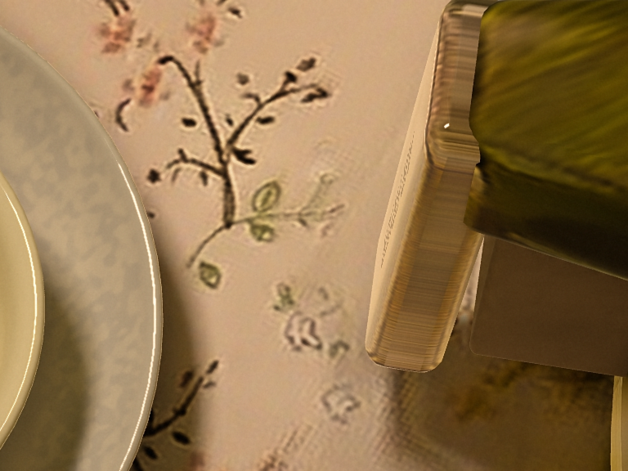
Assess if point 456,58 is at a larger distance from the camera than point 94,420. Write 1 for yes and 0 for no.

0

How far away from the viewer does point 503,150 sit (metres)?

0.523 m

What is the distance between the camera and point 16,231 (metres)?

0.615 m

